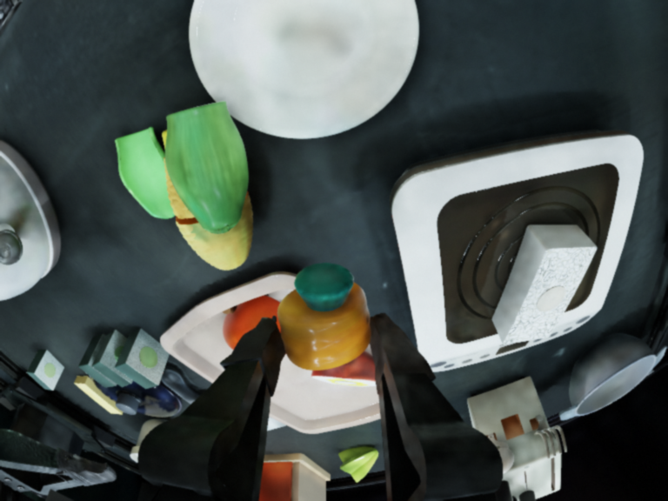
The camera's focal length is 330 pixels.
Which is farther away in this picture, the teal block at (150, 360) or the rectangular block at (556, 275)? The teal block.
Which is farther away in this picture, the white kitchen appliance at (481, 197) or the surface at (12, 373)? The surface at (12, 373).
Which is farther away in this picture, the surface at (608, 326) or the surface at (504, 96)? The surface at (608, 326).
What's the as-the-crow-flies distance from the teal block at (150, 360) to the white kitchen appliance at (481, 197)? Approximately 26.7 centimeters.
How far is the rectangular block at (556, 275) away from the surface at (557, 243)? Approximately 1.8 centimeters.
